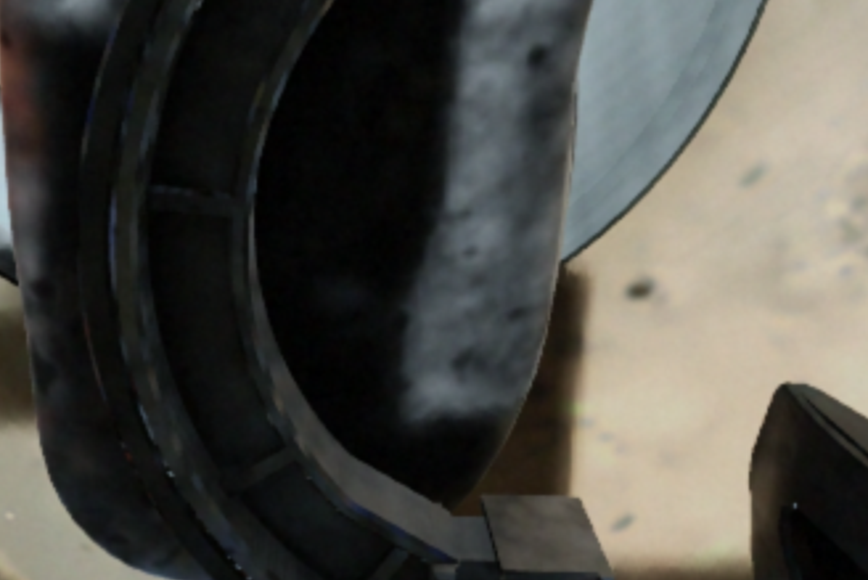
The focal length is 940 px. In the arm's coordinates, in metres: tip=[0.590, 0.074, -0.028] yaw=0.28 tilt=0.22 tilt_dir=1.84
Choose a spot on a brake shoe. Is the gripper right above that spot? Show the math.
Brake shoe: at (181, 199)
Going straight down, the gripper lands at: (310, 278)
Offset right in the image ~ -0.015 m
Offset up in the image ~ 0.019 m
Image right, in the arm's axes = (cos(yaw), sin(yaw)) = (cos(0.28), sin(0.28)) = (0.961, 0.276)
Image up, in the arm's axes = (-sin(yaw), cos(yaw)) = (-0.276, 0.961)
Move = offset right * image right + offset up * image up = -0.015 * (0.961, 0.276) + 0.019 * (-0.276, 0.961) = (-0.020, 0.014) m
New position = tip + move = (0.590, 0.074) + (-0.020, 0.014) = (0.570, 0.088) m
Distance to move = sqrt((-0.020)**2 + 0.014**2) = 0.024 m
Lined up (within 0.02 m)? 0.024 >= 0.02, so no
